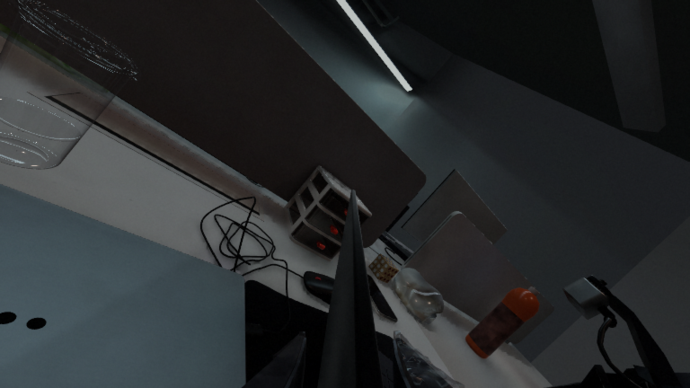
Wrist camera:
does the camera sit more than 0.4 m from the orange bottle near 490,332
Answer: yes
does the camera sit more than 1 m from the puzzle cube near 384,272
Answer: no
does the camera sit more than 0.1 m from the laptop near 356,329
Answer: no
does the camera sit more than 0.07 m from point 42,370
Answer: yes
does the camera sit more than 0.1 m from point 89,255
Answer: yes
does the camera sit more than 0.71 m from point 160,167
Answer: no
